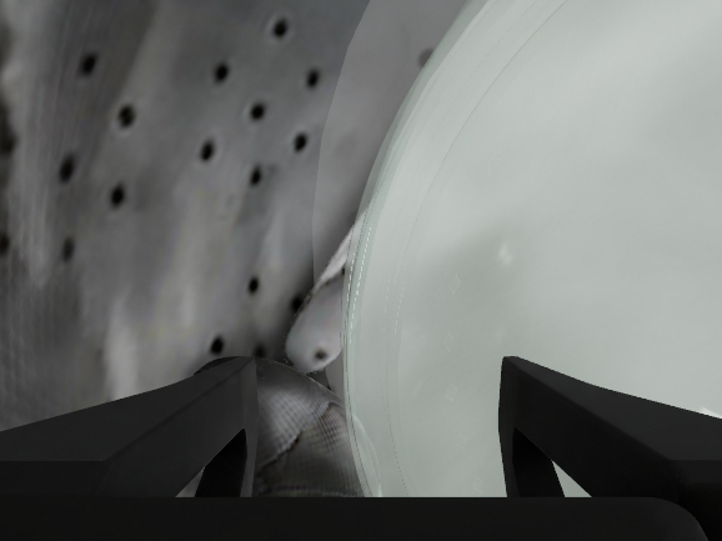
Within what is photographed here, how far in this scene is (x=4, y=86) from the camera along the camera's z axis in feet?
0.377

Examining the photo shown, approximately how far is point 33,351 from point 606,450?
0.089 metres

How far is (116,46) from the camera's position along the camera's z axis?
0.135m

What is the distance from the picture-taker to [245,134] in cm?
17.1

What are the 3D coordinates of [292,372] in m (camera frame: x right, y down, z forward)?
(-0.015, 0.023, 0.193)

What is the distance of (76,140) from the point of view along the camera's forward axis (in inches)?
5.32

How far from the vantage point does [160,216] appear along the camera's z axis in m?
0.161

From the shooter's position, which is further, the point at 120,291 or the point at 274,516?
the point at 120,291

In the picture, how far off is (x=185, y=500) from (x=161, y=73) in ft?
0.309

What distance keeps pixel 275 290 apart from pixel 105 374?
1.89 inches

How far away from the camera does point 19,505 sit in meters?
0.071

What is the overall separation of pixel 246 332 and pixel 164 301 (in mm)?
26

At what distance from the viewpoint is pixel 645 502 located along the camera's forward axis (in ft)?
0.230

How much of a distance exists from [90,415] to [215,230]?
0.266ft

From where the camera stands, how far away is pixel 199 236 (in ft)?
0.561

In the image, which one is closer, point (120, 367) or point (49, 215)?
point (49, 215)

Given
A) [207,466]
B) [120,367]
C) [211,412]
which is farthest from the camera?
[120,367]

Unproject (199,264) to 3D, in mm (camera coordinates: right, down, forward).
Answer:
(-32, -1, 173)

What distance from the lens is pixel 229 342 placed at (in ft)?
0.606

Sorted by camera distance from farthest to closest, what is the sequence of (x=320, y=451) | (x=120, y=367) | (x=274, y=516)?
(x=320, y=451), (x=120, y=367), (x=274, y=516)

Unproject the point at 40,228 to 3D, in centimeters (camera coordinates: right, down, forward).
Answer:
(-4.9, -0.6, 13.2)

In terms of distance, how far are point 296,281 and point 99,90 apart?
73 millimetres
